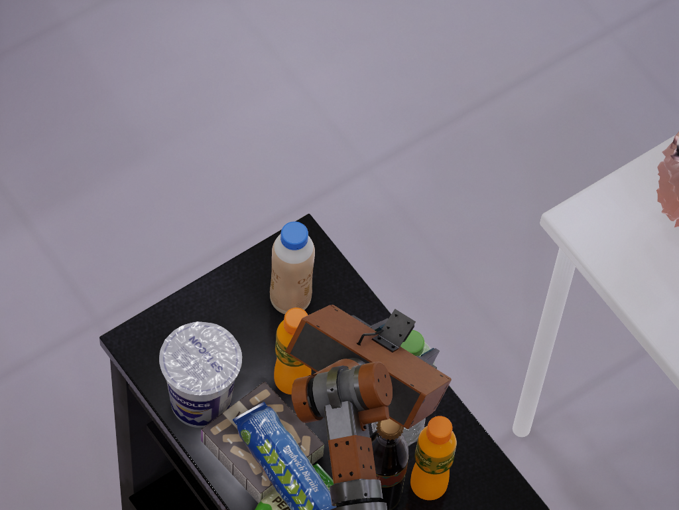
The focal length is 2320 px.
Q: Which object, the beige milk bottle at 296,272 or the spot at pixel 319,394, has more distance to the camera?
Options: the beige milk bottle at 296,272 | the spot at pixel 319,394
A: the beige milk bottle at 296,272
Q: Depth reading at the blue snack packet at 300,479?
Options: 188 centimetres | 385 centimetres | 552 centimetres | 269 centimetres
A: 269 centimetres
Q: depth of the orange juice bottle at 425,468
Options: 782 centimetres | 458 centimetres | 1334 centimetres | 269 centimetres
A: 269 centimetres
Q: Checking: how far is the spot at pixel 246,420 from my camera right now?
Options: 274 centimetres | 525 centimetres
A: 274 centimetres
Q: I want to know how far the spot at pixel 337,424 is from the camera.
Options: 229 centimetres | 464 centimetres | 1901 centimetres | 939 centimetres
A: 229 centimetres
Q: Checking: how far is the spot at pixel 288,276 from my camera right now?
Options: 279 centimetres | 515 centimetres
A: 279 centimetres
